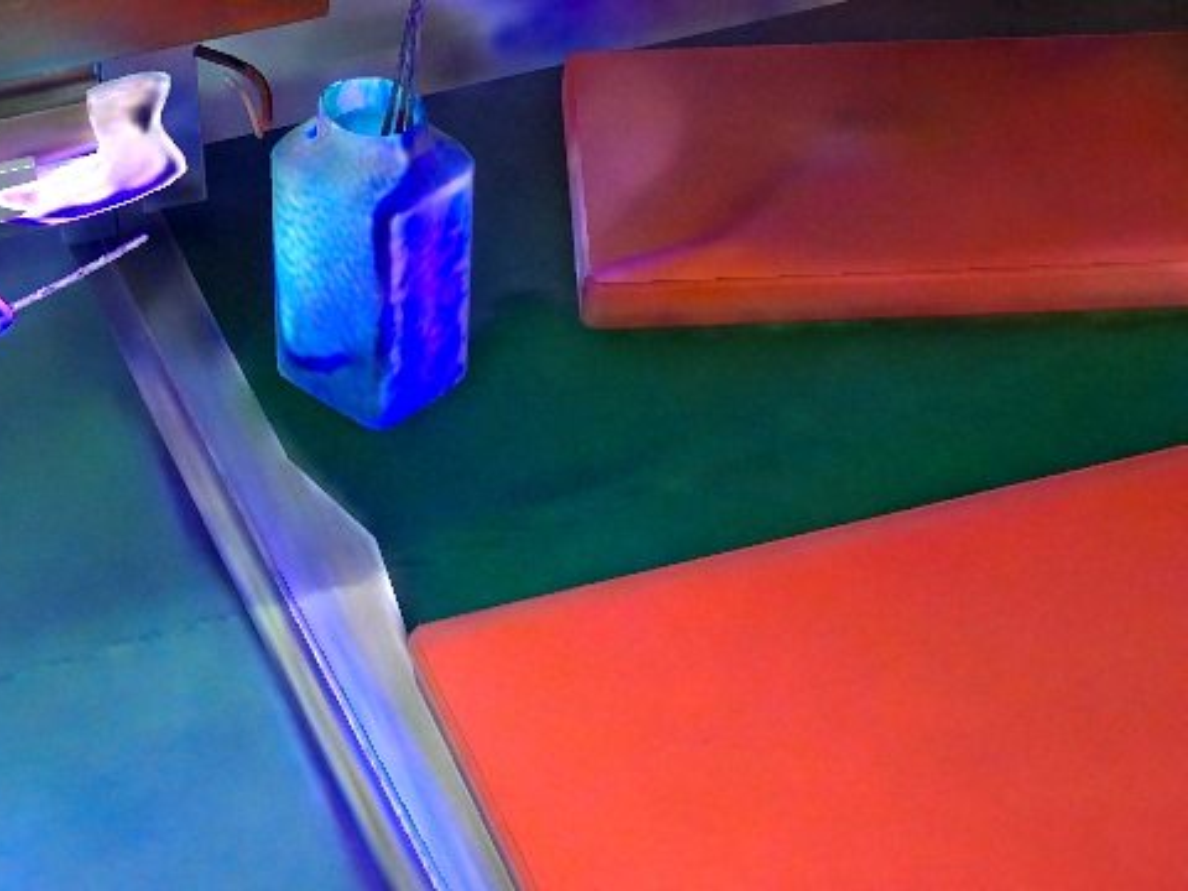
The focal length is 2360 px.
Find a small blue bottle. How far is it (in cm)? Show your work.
Location: (352, 191)
Endpoints: (373, 77), (373, 428)
Apparent size = 428 − 77 = 351 px
Physical size ≈ 13.5 cm
Depth = focal length × physical size / apparent size = 2360 × 13.5 / 351 = 90.8 cm
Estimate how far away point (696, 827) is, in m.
0.74
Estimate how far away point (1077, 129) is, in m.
1.02
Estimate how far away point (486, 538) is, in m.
0.87
